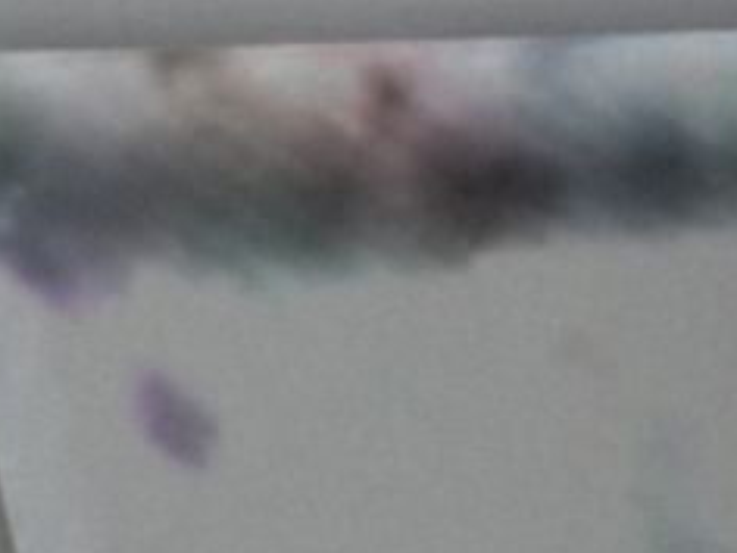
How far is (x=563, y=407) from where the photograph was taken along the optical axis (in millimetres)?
598

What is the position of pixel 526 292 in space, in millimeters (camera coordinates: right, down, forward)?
(12, 1, 602)

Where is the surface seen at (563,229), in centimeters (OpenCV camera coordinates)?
(1.5, -0.4, 60.3)

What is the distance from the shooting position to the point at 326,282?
1.976 feet

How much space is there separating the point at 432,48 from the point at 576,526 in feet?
0.134

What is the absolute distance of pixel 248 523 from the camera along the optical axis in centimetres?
59.5

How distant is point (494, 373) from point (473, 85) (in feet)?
0.077

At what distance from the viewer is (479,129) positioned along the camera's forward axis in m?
0.606

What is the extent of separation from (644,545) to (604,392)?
0.013 meters

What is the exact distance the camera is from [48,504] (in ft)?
1.958

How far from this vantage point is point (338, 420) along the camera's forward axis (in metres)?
0.598

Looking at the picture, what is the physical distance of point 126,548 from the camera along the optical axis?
0.595 metres

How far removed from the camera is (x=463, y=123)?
0.607 m

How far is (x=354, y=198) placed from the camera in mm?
605

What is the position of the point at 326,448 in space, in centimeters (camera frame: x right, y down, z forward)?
(-0.3, 1.3, 59.7)
